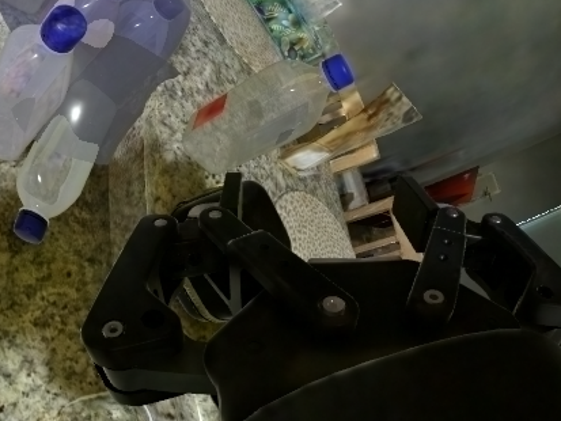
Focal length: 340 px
In the tool frame, the up-or-down offset from the tool line to the surface at [78, 310] is 16.7 centimetres down.
The depth of the bottle located at [209, 140] is 32.6 centimetres.
The picture puts the bag located at [387, 117] at a depth of 52.9 centimetres.
For the tool tip to get to the surface at [80, 292], move it 21.7 centimetres left, 15.7 centimetres down and 7.6 centimetres forward.
For alignment with the surface at [383, 124], the direction of travel is right.
With respect to the fingers, the bag located at [387, 117] is located on the right.
